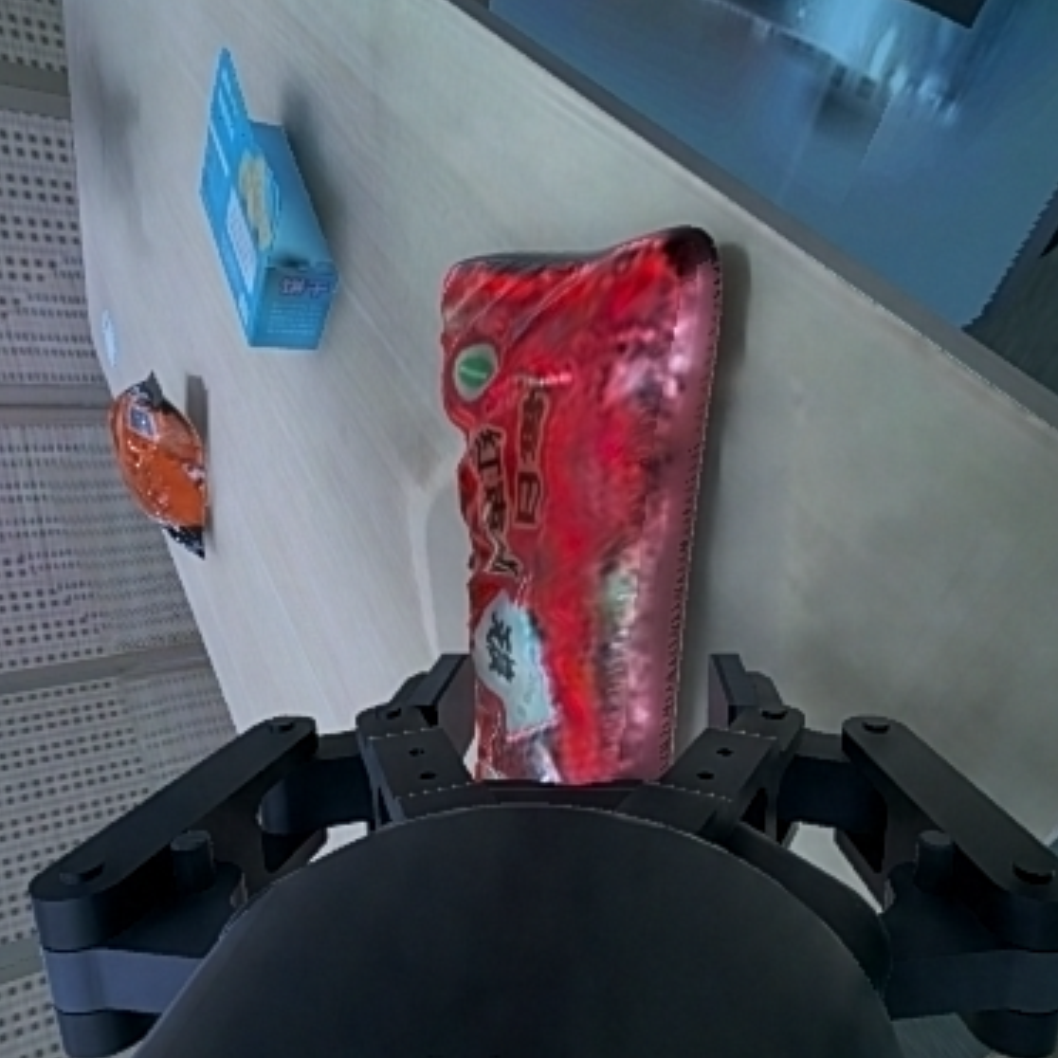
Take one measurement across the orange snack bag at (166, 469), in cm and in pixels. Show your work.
Physical span ≈ 8.3 cm
Edges: (128, 489), (204, 451)
Apparent span = sqrt((204 - 128)^2 + (489 - 451)^2) = 85 px
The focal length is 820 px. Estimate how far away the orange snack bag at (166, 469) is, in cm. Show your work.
Distance from the camera = focal length * physical span / apparent span = 820 * 8.3 / 85 = 80.1 cm
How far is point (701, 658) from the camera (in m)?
0.262
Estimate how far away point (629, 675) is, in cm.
24.8
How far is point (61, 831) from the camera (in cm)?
137.9
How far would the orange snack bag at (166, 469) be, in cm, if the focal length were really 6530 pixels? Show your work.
Distance from the camera = focal length * physical span / apparent span = 6530 * 8.3 / 85 = 637.6 cm
